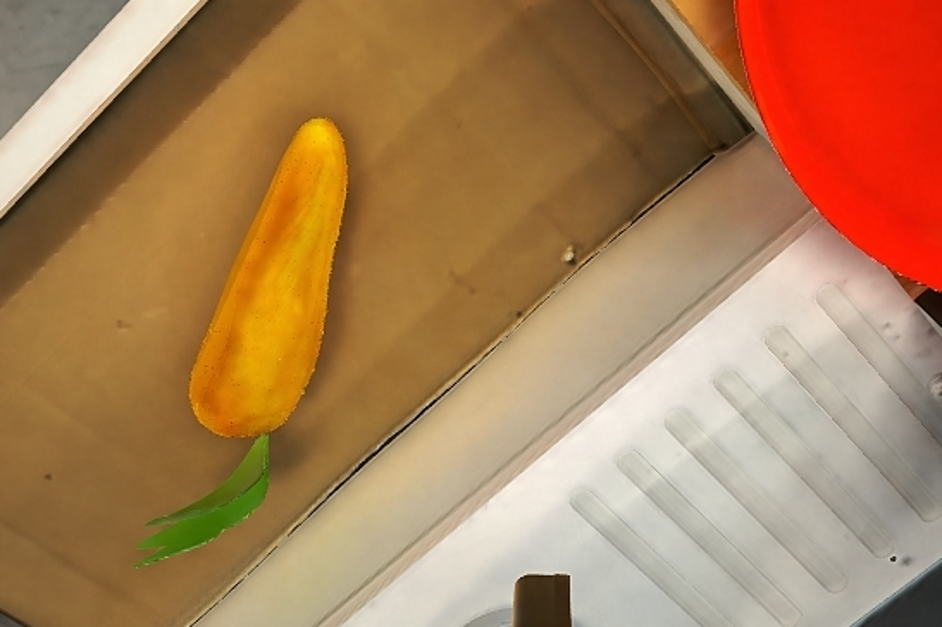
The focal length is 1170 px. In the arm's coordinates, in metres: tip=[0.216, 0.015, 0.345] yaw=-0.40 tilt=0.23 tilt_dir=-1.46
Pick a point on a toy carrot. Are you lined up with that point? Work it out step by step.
Toy carrot: pixel (288, 242)
Going straight down, the gripper lands at: (558, 165)
Gap right in the picture ≈ -0.088 m
Gap up in the picture ≈ -0.012 m
Picture right, in the arm's axes = (cos(yaw), sin(yaw)) = (cos(-0.40), sin(-0.40)) = (0.921, -0.389)
Picture up, in the arm's axes = (-sin(yaw), cos(yaw)) = (0.389, 0.921)
Move = gap right × picture right + gap up × picture up = -0.088 × (0.921, -0.389) + (-0.012) × (0.389, 0.921) = (-0.086, 0.023) m
Goal = tip + move = (0.216, 0.015) + (-0.086, 0.023) = (0.130, 0.038) m
Distance to move = √((-0.086)² + 0.023²) = 0.089 m
Lined up (within 0.02 m)? 0.089 ≥ 0.02, so no
